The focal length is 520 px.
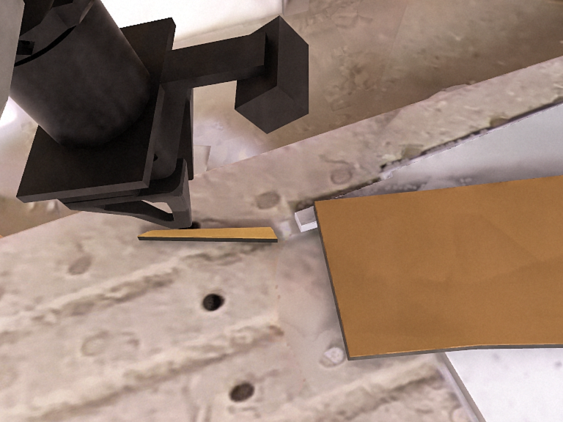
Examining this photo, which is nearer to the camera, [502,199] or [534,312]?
[534,312]

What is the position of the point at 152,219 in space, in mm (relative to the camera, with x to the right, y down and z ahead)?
(-78, 5, 315)

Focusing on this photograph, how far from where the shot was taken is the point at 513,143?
402 millimetres

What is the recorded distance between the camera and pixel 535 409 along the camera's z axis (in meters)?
0.306

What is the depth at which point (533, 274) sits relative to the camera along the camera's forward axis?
332 mm

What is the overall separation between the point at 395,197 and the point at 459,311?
0.086 metres

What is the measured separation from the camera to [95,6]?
21.1 cm

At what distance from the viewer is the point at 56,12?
0.189 m

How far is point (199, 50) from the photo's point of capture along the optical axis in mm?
235

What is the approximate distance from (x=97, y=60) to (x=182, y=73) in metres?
0.036

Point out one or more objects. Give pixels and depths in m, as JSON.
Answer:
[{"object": "brown board", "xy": [536, 230], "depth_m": 0.348}]

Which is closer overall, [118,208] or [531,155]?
[118,208]

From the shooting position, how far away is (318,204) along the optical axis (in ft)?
1.163

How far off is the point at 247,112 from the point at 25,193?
110 mm

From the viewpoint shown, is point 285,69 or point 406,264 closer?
point 285,69

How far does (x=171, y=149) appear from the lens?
26.0 centimetres

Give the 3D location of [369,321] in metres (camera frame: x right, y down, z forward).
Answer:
(0.052, 0.067, 0.315)

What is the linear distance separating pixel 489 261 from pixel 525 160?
104mm
